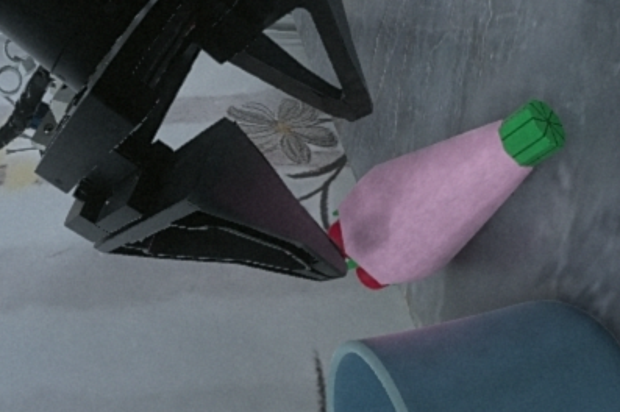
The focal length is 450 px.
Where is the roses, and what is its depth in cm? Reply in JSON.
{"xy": [411, 194], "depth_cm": 16.3}
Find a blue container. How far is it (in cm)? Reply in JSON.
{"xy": [516, 381], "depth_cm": 9.7}
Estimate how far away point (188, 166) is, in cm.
9.5
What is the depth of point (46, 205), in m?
0.294
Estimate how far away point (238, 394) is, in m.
0.235
